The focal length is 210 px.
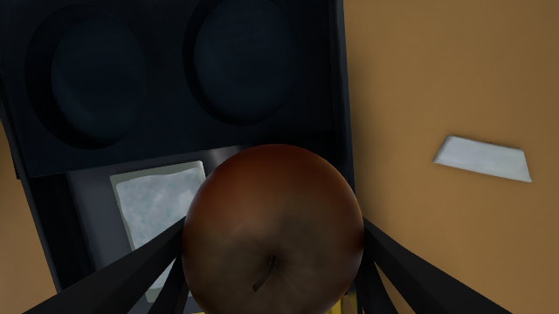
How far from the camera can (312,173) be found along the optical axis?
0.077 metres

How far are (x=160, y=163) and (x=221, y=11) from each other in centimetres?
11.0

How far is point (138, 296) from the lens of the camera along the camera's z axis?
6.1 centimetres

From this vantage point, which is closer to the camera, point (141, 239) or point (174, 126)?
point (174, 126)

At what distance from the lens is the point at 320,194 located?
74mm

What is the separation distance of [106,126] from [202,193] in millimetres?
111

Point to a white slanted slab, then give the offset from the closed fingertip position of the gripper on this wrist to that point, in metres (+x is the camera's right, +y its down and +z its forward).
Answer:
(485, 160), offset (0.204, -0.028, 0.097)

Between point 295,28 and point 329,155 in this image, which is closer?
point 295,28

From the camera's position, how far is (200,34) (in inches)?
5.32

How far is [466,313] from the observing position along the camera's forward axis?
0.156ft

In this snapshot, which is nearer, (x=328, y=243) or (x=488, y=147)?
(x=328, y=243)

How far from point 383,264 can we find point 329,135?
0.301ft

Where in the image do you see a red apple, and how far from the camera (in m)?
[261, 255], 0.074 m

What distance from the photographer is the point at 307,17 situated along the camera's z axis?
123 mm

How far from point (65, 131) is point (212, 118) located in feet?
0.318

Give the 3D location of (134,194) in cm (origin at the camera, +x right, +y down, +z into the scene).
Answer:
(-10.2, 2.7, 14.7)

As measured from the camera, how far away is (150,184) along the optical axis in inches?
5.80

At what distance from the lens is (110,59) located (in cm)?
13.6

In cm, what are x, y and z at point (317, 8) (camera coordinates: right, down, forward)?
(2.2, -8.7, 12.3)
